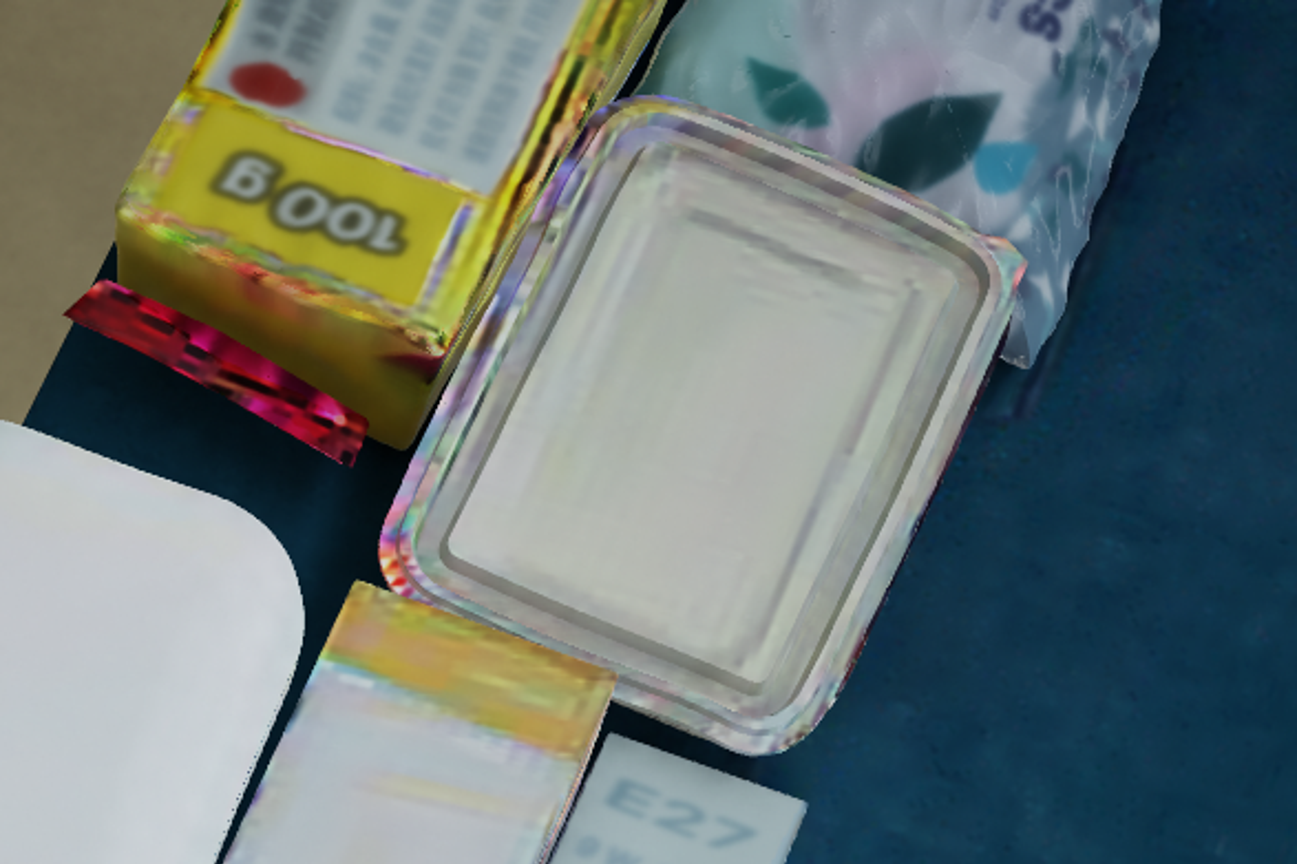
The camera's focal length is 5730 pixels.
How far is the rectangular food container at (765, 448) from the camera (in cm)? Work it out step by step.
Actual span ≈ 12.6 cm
Opposite edges: (485, 313), (918, 522)
Span in pixels = √((918 − 485)² + (522 − 313)²) = 481 px
Depth = focal length × actual span ÷ span in pixels = 5730 × 12.6 ÷ 481 = 150.1 cm
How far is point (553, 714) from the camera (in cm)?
143.8
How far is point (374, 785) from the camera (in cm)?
142.4
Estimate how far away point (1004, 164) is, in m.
1.573
